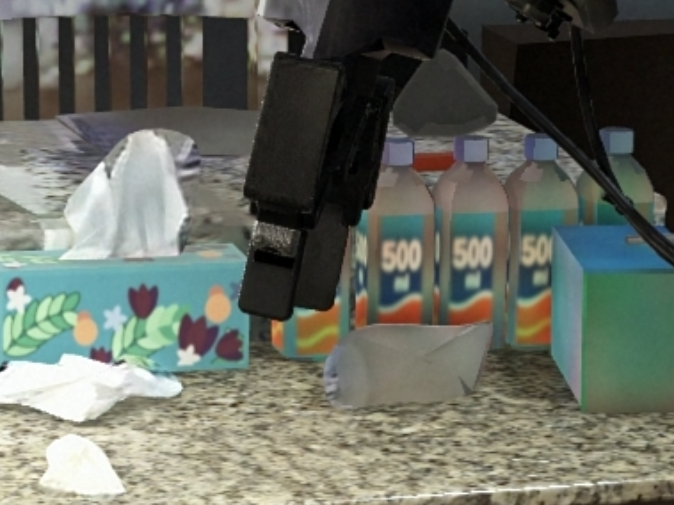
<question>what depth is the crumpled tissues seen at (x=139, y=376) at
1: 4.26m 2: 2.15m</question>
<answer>2</answer>
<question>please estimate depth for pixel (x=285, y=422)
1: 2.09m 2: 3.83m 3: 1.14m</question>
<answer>1</answer>
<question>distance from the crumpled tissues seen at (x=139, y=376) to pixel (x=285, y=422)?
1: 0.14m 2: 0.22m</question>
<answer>1</answer>
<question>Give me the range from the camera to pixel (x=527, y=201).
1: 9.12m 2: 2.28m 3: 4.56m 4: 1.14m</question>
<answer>2</answer>
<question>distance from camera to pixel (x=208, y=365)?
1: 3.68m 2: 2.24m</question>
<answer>2</answer>
